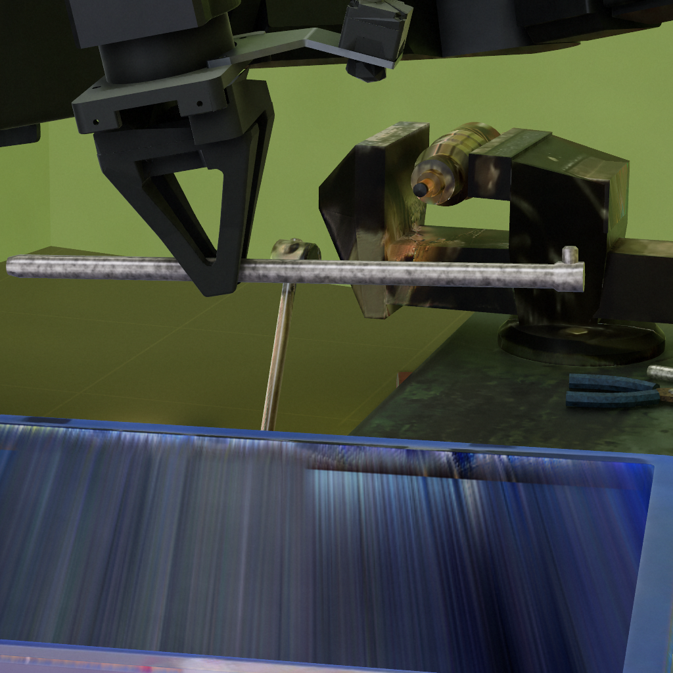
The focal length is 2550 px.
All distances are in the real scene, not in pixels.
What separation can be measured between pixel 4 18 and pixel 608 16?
497 mm

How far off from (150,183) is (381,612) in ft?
0.818

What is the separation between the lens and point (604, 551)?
1182 mm

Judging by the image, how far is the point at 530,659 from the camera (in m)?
1.203

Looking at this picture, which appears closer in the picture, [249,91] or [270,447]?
[249,91]

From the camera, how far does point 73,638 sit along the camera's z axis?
4.073 ft

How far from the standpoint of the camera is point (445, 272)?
1.093 metres

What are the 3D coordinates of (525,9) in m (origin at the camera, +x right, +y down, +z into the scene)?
(0.140, -0.241, 1.880)

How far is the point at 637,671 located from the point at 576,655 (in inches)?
10.84

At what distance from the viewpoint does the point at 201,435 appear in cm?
120.4

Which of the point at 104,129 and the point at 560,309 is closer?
the point at 104,129

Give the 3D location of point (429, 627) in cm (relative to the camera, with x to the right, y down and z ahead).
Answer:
(4.4, 13.8, 120.7)

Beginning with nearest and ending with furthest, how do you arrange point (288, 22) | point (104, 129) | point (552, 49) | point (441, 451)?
point (104, 129), point (441, 451), point (288, 22), point (552, 49)

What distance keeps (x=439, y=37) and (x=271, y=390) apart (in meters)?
0.381

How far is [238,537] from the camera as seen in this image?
1.212m

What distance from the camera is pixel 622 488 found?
3.846 ft

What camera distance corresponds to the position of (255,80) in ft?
3.618
